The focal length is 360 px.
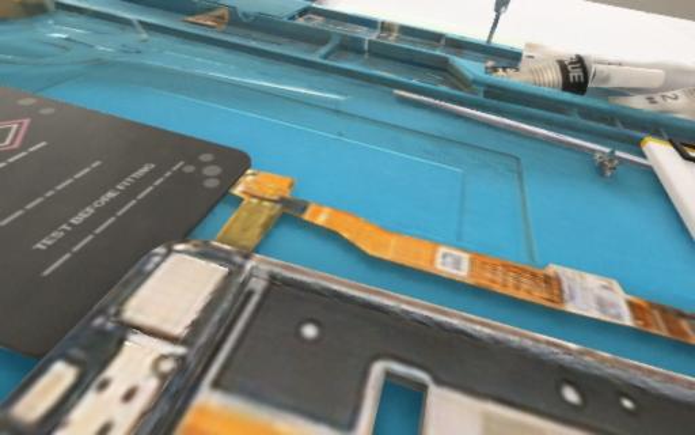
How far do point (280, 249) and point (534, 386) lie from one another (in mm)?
58

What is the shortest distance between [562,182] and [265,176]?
3.94 inches

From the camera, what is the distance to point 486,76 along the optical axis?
0.555 feet

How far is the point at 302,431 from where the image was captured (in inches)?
2.13

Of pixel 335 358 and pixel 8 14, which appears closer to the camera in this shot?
pixel 335 358

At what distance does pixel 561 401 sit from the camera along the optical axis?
62 millimetres

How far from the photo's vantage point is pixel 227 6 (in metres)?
0.205

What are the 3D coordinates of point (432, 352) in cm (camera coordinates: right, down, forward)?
(1.6, 2.5, 6.6)

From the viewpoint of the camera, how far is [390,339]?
67 mm

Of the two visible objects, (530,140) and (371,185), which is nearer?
(371,185)

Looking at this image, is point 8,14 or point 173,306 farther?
point 8,14

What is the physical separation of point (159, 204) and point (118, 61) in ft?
0.343

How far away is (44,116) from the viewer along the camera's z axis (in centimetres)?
11.2

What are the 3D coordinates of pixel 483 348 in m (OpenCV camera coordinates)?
(0.026, 0.025, 0.068)

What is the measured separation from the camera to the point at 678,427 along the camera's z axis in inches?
2.42

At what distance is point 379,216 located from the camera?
9.9 centimetres

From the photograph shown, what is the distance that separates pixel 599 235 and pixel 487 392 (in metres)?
0.069
